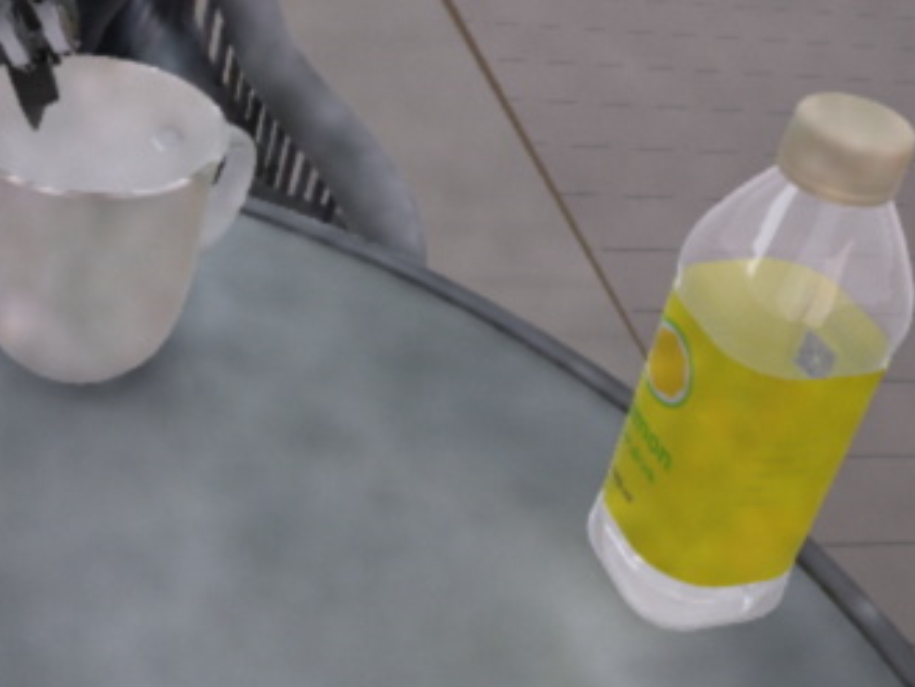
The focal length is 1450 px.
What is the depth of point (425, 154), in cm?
224.2
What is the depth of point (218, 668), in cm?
44.3
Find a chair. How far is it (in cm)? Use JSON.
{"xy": [288, 96], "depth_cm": 77.1}
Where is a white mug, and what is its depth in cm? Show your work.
Position in the image: (93, 283)
Edge pixels: (89, 56), (137, 365)
Span in pixels = √((137 - 89)² + (365 - 56)²) = 313 px
True span ≈ 11.6 cm
Depth = focal length · true span / span in pixels = 1450 · 11.6 / 313 = 53.7 cm
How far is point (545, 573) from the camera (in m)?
0.494
